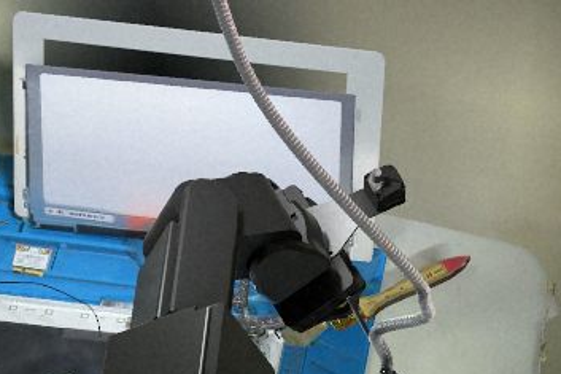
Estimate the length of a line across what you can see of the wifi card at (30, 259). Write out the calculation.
True size ≈ 3.1 cm
Opposite edges: (13, 257), (49, 263)
Size in the image = sqrt((49 - 13)^2 + (263 - 257)^2) = 36 px
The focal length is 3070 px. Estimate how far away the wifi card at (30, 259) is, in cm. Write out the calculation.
Distance from the camera = focal length * true size / size in the image = 3070 * 3.1 / 36 = 264.4 cm
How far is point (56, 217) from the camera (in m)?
2.588
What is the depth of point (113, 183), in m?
2.559
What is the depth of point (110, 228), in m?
2.583
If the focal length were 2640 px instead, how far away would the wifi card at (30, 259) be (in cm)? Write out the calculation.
Distance from the camera = focal length * true size / size in the image = 2640 * 3.1 / 36 = 227.3 cm
